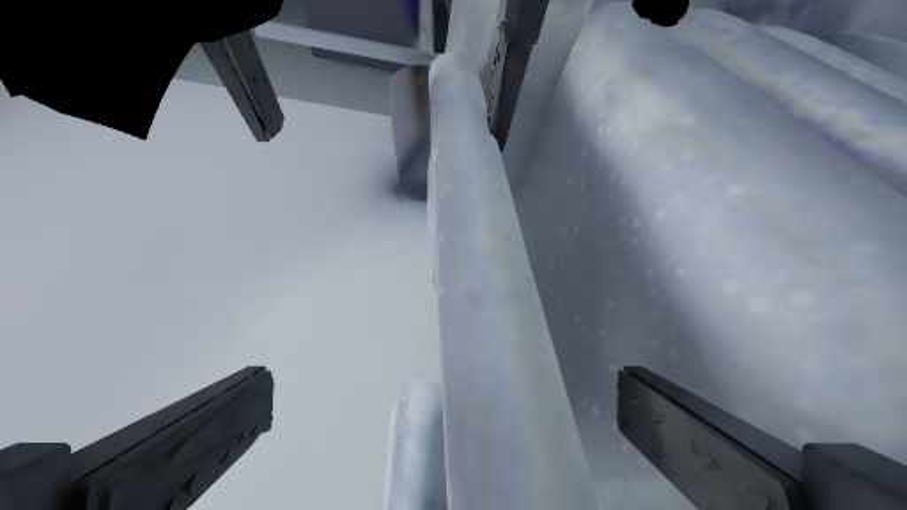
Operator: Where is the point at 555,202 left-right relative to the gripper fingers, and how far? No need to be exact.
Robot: right: 6 cm
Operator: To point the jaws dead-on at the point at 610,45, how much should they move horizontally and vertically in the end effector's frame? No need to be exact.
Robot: right: 7 cm / up: 13 cm
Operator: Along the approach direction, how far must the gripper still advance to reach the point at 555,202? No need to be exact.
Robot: 9 cm
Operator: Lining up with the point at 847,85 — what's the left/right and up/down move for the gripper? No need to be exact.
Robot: right: 14 cm / up: 9 cm
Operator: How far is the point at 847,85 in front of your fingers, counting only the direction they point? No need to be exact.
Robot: 3 cm
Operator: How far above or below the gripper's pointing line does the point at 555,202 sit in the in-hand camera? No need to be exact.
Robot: up: 6 cm
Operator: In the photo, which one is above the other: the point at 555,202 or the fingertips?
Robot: the point at 555,202
